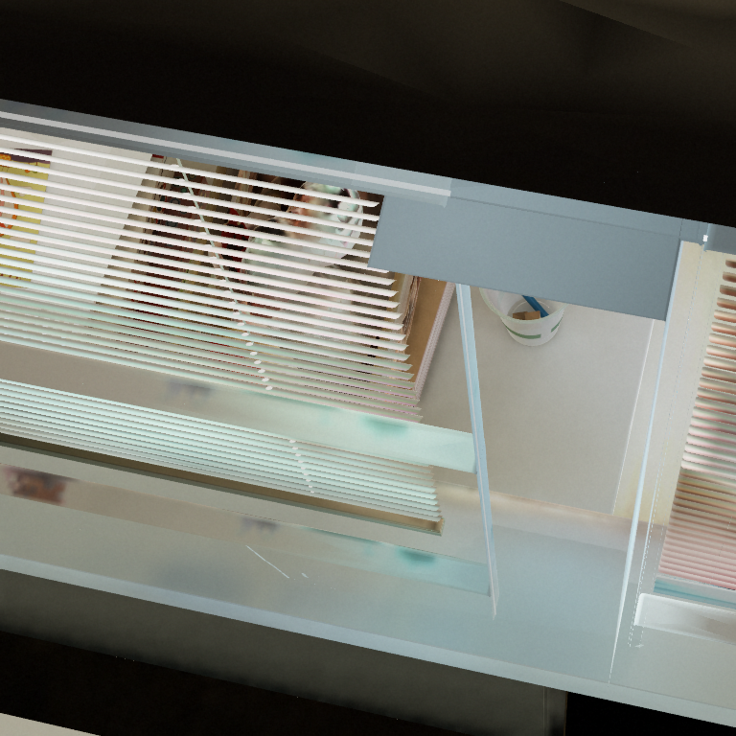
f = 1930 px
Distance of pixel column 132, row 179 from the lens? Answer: 6.1 feet
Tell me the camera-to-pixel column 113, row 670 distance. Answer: 9.5 feet
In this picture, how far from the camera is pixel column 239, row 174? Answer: 6.0 feet
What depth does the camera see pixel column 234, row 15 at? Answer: 2.7 feet
